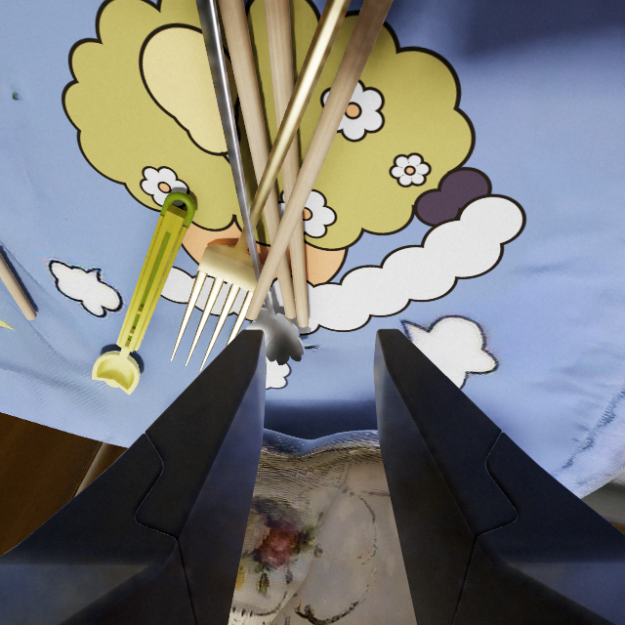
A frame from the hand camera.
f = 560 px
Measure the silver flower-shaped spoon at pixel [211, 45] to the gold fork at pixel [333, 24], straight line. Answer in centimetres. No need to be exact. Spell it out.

Three centimetres

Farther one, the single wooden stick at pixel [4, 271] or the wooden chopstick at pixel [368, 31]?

The single wooden stick

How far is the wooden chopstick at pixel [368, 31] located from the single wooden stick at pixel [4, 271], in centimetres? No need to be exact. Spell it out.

Nineteen centimetres

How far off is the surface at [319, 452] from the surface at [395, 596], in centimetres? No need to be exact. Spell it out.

Eight centimetres

